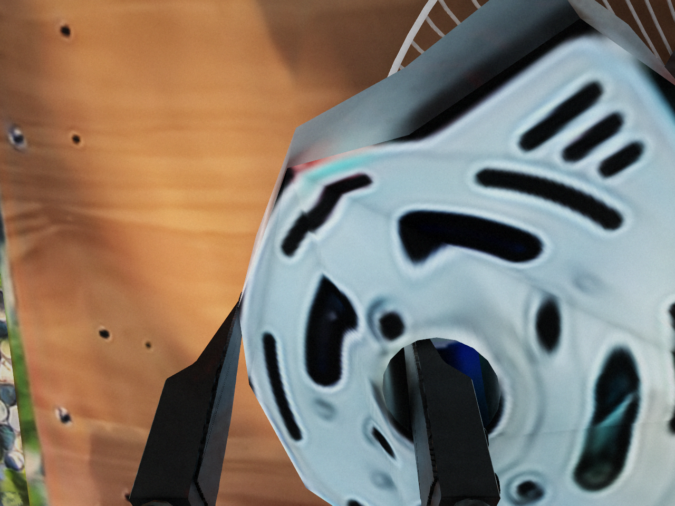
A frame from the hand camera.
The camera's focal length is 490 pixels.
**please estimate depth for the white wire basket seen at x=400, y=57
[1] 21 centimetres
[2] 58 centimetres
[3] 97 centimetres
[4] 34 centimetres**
[1]

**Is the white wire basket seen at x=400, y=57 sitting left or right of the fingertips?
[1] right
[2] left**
[1]

